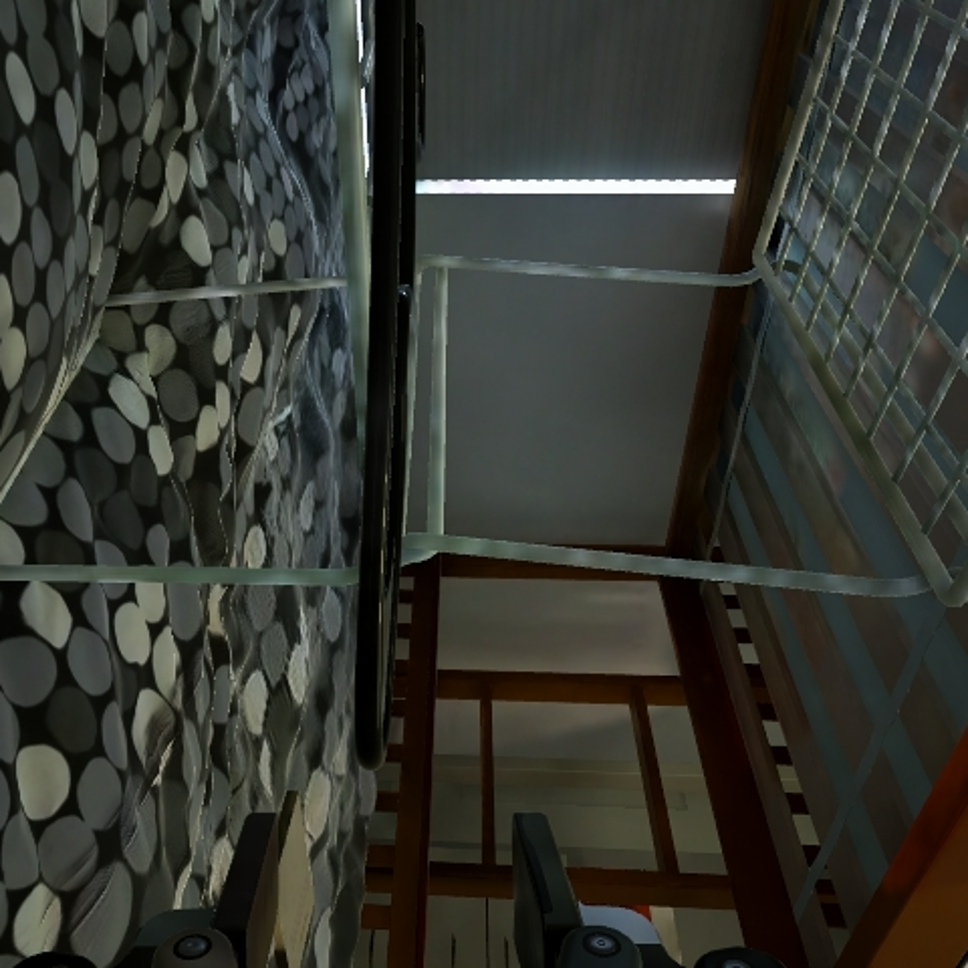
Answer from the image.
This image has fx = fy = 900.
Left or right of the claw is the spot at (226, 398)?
Left

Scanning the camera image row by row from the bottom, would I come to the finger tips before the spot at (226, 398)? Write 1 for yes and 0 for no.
1

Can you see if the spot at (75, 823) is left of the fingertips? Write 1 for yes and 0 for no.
1

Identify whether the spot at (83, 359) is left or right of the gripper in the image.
Left

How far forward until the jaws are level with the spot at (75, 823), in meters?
Approx. 0.178 m

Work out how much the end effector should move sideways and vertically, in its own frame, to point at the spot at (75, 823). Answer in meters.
Left 0.133 m, down 0.099 m

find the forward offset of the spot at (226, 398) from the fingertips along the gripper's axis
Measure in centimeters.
Approx. 43.1 cm

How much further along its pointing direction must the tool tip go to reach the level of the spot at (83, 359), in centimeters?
Approx. 32.2 cm

